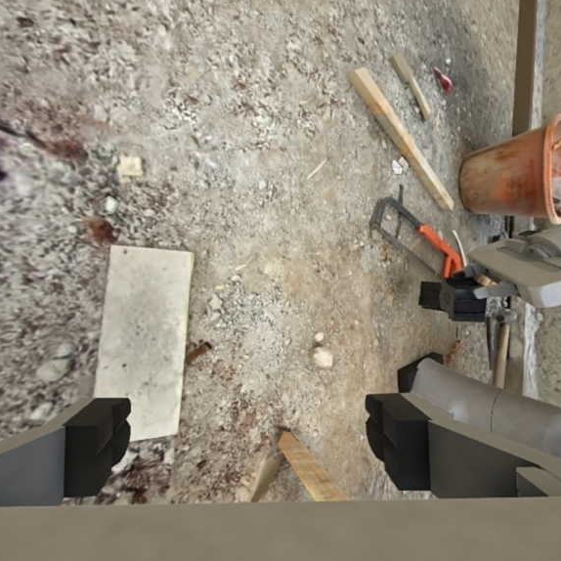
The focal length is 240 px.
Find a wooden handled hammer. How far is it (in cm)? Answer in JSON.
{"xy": [500, 349], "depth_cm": 85.9}
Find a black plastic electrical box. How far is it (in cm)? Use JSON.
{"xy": [457, 306], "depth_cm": 43.8}
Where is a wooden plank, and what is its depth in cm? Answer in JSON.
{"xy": [312, 482], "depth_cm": 32.8}
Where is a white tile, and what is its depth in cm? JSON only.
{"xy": [140, 292], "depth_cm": 30.8}
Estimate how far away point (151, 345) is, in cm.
31.1
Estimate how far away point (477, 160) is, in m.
0.725
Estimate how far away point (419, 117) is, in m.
0.644
